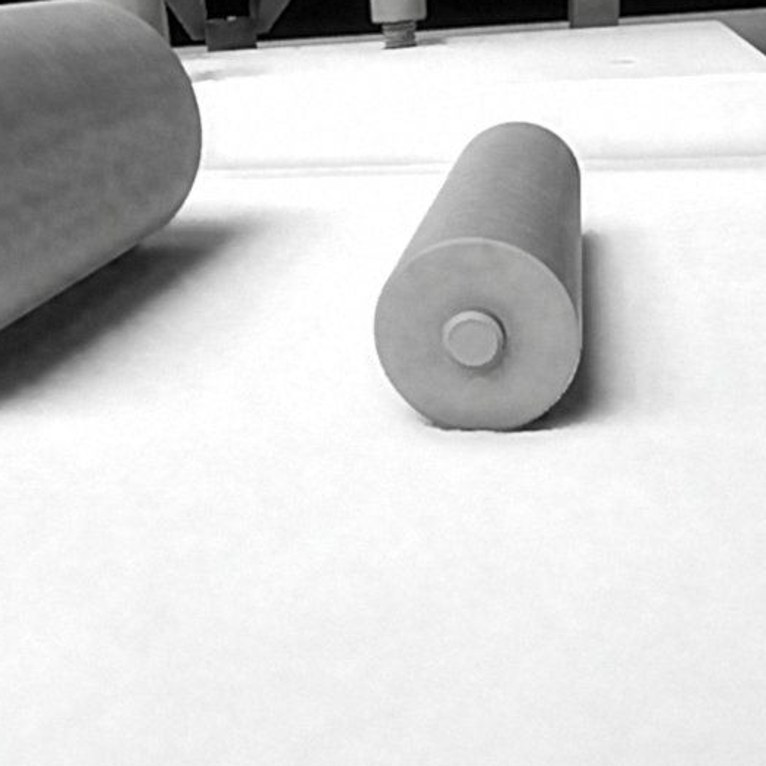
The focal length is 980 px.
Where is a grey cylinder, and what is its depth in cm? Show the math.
Location: (493, 218)
Opposite edges: (388, 276), (581, 276)
Size in pixels = 581 - 388 = 193 px
Physical size ≈ 1.5 cm
Distance = focal length · physical size / size in pixels = 980 · 1.5 / 193 = 7.6 cm
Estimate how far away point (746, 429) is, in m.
0.070
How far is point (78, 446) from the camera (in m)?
0.077
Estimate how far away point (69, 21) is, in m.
0.110
